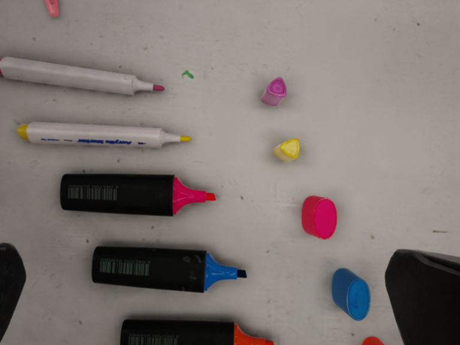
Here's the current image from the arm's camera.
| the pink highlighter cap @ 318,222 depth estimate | 26 cm |
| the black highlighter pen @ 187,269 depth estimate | 27 cm |
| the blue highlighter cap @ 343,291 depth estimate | 27 cm |
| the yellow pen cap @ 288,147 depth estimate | 26 cm |
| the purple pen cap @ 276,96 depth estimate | 27 cm |
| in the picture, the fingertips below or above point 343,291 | Above |
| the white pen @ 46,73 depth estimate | 28 cm |
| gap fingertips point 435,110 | 26 cm |
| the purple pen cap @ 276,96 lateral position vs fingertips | Right 4 cm |
